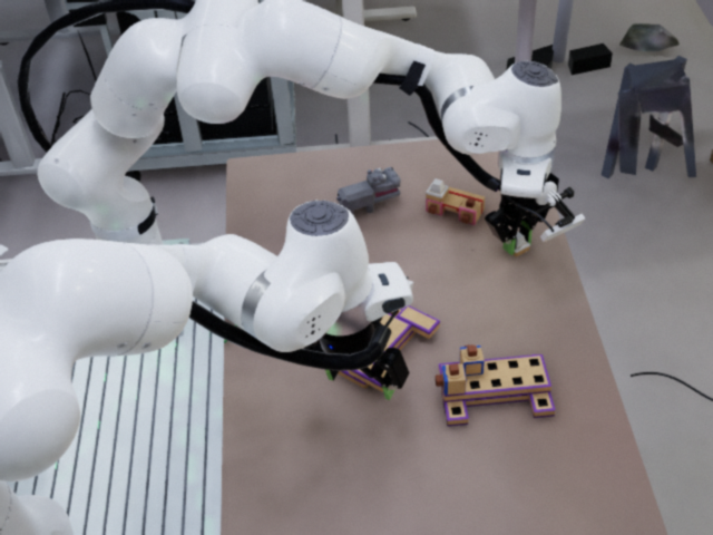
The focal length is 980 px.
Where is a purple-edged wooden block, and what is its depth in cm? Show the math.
Location: (418, 321)
Opposite edges: (400, 312), (436, 330)
Apparent size = √((436 − 400)² + (330 − 312)²) = 40 px
Physical size ≈ 6.5 cm
Distance from the camera = focal length × physical size ÷ apparent size = 980 × 6.5 ÷ 40 = 159.2 cm
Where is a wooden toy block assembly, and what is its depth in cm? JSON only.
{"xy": [469, 211], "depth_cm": 173.7}
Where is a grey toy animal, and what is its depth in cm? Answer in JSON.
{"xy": [388, 186], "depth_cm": 176.4}
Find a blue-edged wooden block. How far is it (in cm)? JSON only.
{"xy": [476, 357], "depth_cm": 145.0}
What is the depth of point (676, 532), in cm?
226.0
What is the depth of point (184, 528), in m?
1.50
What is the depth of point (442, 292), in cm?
164.2
